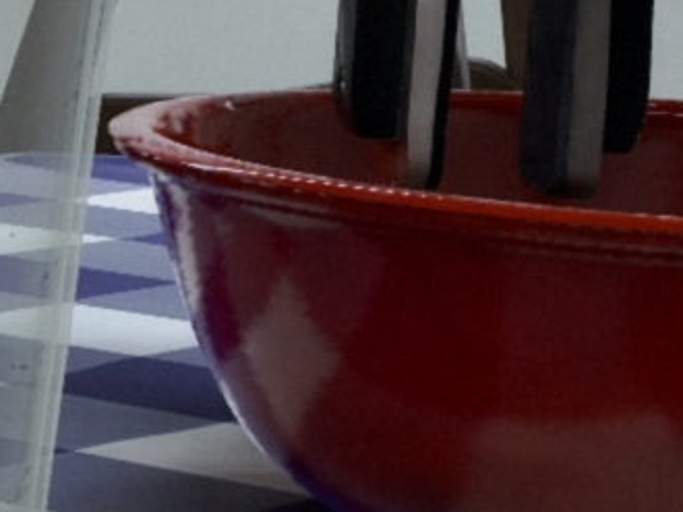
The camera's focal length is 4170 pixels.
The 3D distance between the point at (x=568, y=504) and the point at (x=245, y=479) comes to 102 millimetres.
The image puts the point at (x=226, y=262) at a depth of 541 millimetres.
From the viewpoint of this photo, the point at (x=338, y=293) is 524 millimetres away.
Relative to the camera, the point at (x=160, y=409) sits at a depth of 669 millimetres.
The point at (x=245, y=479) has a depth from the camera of 615 millimetres.
